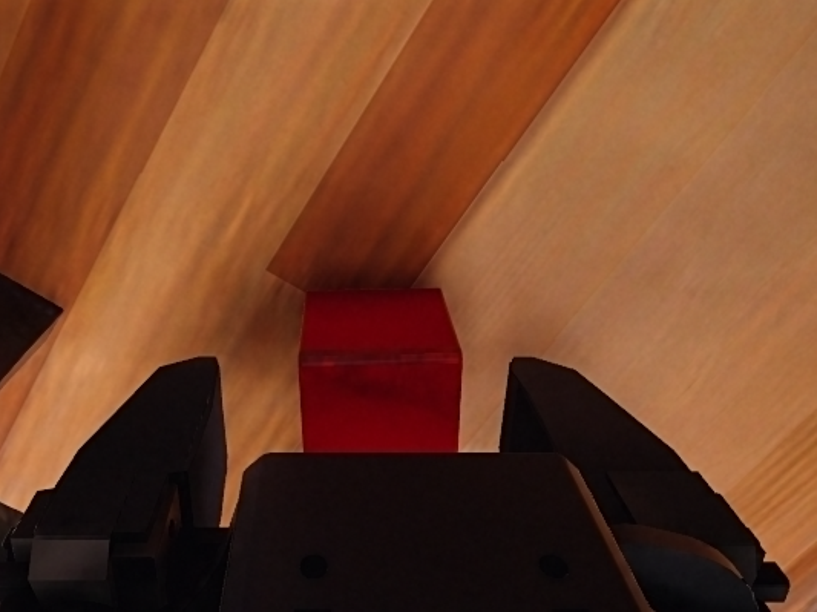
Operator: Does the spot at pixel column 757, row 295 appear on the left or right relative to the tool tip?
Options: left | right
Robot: right
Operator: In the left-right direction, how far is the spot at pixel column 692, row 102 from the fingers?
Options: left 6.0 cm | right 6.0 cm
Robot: right 6.0 cm
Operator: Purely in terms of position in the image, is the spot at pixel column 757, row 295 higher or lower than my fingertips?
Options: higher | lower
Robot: higher
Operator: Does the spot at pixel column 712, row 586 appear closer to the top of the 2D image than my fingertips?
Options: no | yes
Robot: no
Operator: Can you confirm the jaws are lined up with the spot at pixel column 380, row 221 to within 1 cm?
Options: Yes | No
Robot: No
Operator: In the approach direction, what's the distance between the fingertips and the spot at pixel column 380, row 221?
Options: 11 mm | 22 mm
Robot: 22 mm
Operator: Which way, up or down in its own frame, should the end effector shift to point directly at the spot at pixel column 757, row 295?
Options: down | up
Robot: up
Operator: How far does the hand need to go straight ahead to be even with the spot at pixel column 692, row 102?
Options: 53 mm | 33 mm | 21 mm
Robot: 21 mm
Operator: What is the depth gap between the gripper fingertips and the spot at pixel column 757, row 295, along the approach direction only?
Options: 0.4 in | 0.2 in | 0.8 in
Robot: 0.8 in
